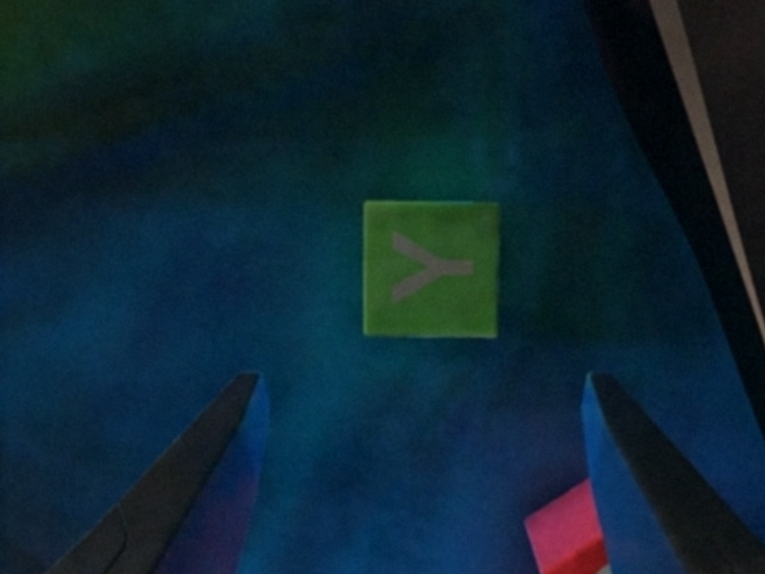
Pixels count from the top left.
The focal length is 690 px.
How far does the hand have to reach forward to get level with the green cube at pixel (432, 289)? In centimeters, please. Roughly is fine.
~3 centimetres
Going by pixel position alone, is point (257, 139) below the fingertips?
No
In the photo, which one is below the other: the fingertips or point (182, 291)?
The fingertips
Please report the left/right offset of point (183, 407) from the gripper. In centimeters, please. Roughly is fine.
7 centimetres to the left
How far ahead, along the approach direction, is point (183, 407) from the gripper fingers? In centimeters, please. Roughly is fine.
~3 centimetres
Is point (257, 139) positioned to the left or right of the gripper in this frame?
Left
